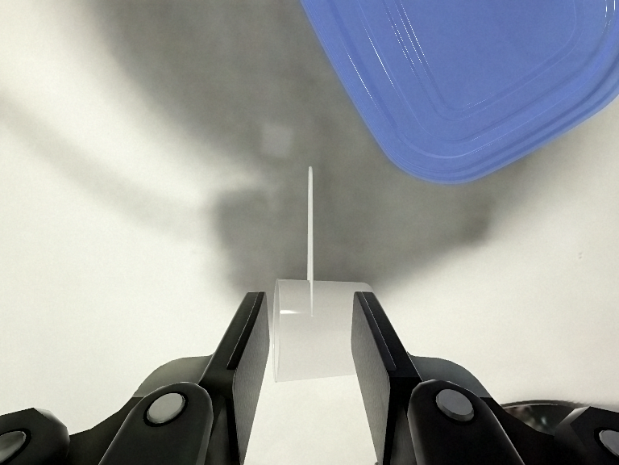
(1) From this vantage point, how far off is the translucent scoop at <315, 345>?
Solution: Roughly 108 millimeters.
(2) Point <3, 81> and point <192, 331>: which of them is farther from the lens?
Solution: Point <192, 331>.
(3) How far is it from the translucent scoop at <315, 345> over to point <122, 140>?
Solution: Roughly 129 millimeters.
